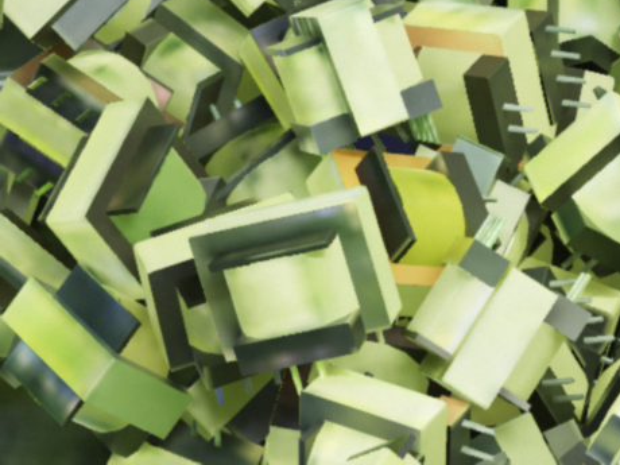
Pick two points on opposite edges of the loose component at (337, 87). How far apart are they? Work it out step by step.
True size: about 2.0 cm
Edge pixels: (289, 104), (416, 61)
Apparent size = sqrt((416 - 289)^2 + (104 - 61)^2) = 134 px
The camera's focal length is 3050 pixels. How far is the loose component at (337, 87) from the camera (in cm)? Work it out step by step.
Distance from the camera = focal length * true size / apparent size = 3050 * 2.0 / 134 = 45.5 cm
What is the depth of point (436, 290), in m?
0.424
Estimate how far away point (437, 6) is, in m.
0.462
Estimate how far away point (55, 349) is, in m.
0.438
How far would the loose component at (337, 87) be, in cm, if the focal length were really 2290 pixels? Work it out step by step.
Distance from the camera = focal length * true size / apparent size = 2290 * 2.0 / 134 = 34.2 cm
